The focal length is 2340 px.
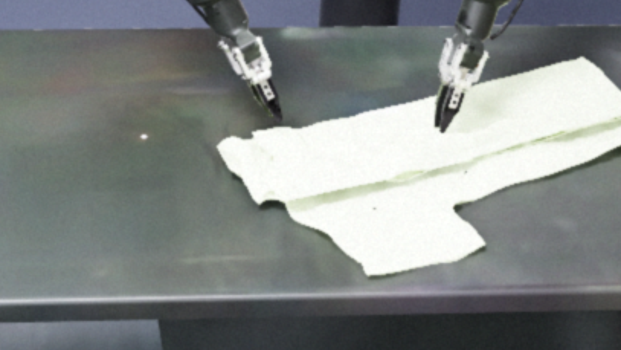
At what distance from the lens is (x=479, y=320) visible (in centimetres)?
368.4

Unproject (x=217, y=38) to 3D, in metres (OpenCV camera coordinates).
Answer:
(-0.130, -0.189, 3.265)

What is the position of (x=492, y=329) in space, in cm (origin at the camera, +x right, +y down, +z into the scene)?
(28.8, 24.5, 370.0)

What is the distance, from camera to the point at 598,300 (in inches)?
113.63

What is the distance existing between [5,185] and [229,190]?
0.285 m

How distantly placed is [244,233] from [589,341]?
99.1cm

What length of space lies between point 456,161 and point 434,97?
0.525ft

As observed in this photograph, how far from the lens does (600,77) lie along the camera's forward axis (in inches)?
126.82

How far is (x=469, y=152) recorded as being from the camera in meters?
3.055

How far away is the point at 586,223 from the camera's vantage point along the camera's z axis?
298.3 cm

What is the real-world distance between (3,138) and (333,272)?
1.617ft

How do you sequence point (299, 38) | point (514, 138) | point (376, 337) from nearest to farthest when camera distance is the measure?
point (514, 138) < point (299, 38) < point (376, 337)

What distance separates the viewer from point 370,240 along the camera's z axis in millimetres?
2920

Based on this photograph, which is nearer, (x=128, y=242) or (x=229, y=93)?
(x=128, y=242)

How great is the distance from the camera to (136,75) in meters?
3.182

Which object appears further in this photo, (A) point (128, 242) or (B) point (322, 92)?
(B) point (322, 92)

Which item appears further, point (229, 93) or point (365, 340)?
point (365, 340)

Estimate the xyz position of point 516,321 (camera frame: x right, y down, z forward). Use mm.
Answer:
(327, 232, 3698)

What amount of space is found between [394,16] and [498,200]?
773 millimetres

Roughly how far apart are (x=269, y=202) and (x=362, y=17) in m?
0.775

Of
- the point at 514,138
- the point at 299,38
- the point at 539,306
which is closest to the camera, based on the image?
the point at 539,306

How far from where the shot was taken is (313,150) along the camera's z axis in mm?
3041

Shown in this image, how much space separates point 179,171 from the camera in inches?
118.77
